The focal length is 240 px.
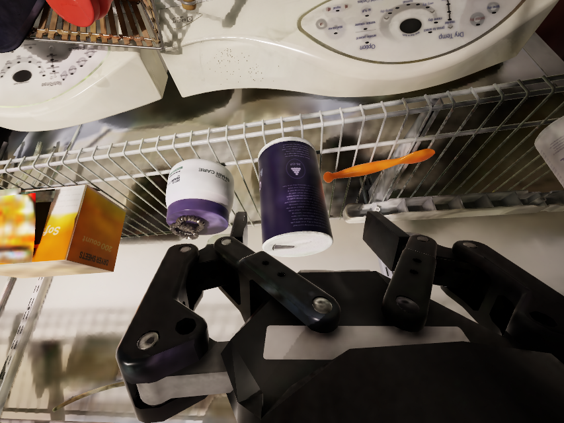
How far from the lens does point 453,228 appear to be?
565 millimetres

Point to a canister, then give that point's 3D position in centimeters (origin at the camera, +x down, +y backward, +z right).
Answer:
(298,203), at (-0.9, -27.4, 1.6)

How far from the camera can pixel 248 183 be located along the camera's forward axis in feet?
2.223

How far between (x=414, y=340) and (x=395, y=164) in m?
0.349

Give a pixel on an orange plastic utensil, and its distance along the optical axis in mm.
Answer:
[374, 166], 379 mm

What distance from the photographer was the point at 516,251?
532mm

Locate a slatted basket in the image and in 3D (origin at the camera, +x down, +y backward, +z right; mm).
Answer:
[81, 33], at (-292, -368, -330)

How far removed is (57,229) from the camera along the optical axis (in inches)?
13.13

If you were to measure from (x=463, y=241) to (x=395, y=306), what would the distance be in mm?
72

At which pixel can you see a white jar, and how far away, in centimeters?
[215, 180], 33.5 centimeters

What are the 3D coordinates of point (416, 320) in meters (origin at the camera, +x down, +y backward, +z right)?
(0.031, -0.072, 0.037)

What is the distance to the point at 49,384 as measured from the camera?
49.4 cm

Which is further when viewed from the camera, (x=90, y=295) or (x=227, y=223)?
(x=90, y=295)

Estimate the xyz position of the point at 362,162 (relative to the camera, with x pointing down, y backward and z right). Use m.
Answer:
(-0.130, -0.666, 0.208)

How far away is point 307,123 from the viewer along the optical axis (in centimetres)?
75.4

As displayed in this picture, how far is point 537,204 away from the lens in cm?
51.1

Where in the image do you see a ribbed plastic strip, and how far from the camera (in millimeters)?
(430, 205), 496 millimeters

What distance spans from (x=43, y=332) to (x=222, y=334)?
1.519 ft

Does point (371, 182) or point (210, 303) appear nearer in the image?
point (210, 303)

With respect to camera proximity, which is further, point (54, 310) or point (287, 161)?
point (54, 310)

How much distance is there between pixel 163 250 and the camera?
2.007ft

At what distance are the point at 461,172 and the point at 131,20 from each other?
0.758 meters
